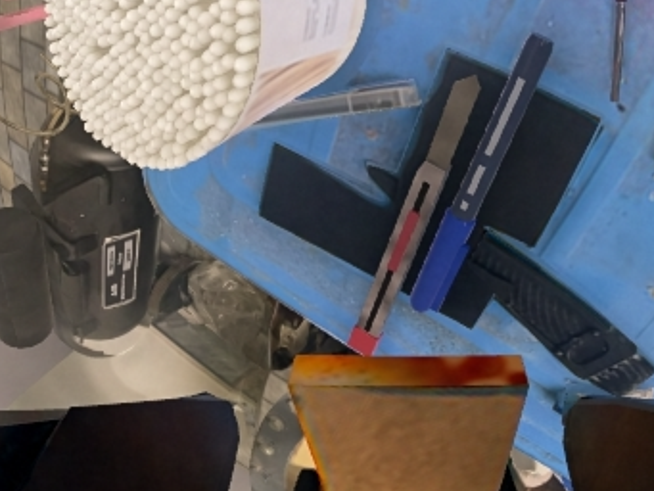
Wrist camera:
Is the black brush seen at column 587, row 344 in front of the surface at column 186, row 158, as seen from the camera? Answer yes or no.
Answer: No
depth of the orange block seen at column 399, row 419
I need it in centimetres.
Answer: 8.8 centimetres
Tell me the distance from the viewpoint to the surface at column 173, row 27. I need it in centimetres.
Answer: 14.3 centimetres
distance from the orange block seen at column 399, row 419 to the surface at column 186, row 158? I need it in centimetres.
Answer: 11.1 centimetres
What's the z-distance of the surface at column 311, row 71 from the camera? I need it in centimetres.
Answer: 18.0 centimetres
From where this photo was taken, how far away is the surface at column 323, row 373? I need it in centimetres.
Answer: 8.9 centimetres
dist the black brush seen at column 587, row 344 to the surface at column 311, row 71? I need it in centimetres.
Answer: 15.0 centimetres
